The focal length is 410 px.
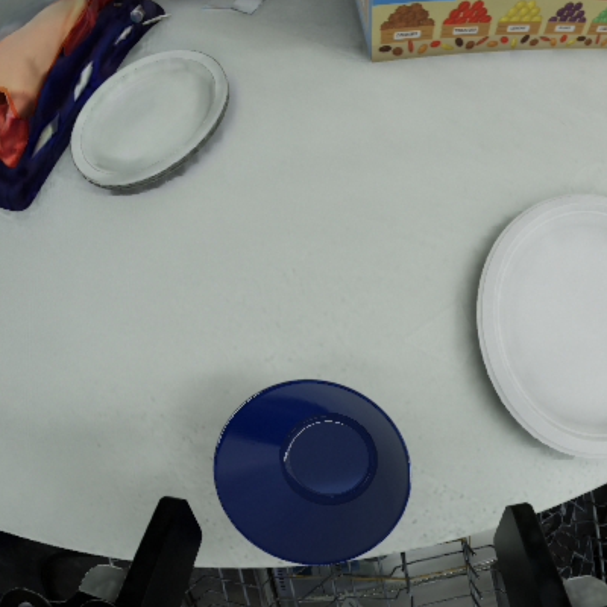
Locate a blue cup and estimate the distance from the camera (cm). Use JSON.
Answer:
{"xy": [333, 443], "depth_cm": 21.9}

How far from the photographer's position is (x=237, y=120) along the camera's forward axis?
309mm

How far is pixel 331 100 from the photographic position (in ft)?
0.985

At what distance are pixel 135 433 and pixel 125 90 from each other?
0.304 meters

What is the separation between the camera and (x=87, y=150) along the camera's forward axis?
30.9cm

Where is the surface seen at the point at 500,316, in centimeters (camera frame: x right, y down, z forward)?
(11.3, 1.1, 21.9)

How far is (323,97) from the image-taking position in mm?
302

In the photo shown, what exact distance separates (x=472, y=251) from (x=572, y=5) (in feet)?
0.844

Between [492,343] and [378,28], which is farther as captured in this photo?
[378,28]

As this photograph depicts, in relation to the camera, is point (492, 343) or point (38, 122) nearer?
point (492, 343)

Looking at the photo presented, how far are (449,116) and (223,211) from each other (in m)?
0.189

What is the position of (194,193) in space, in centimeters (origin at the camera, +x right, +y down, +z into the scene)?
(-8.3, -7.9, 29.3)

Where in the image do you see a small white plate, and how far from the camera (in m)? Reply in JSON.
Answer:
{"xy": [106, 150], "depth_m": 0.314}

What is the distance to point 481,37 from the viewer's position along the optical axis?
277mm

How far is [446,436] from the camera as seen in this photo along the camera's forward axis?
218 mm

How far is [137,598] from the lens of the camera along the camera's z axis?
0.074 metres

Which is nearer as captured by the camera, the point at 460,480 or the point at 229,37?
the point at 460,480

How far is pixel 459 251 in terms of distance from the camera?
0.813 feet

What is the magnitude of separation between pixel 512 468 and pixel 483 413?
0.039 meters
